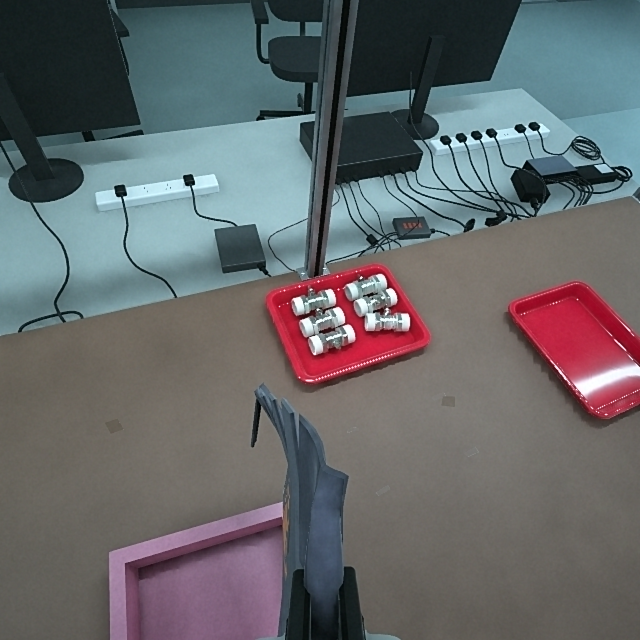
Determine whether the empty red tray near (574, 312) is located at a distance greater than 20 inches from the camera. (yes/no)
yes
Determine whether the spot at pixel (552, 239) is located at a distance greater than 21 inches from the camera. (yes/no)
yes
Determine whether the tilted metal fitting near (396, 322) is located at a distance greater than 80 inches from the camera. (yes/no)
no
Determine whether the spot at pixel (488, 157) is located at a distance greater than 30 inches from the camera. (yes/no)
yes
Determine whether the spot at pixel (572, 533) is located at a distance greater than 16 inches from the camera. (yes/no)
yes
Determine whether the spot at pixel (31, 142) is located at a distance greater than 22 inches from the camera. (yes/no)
yes
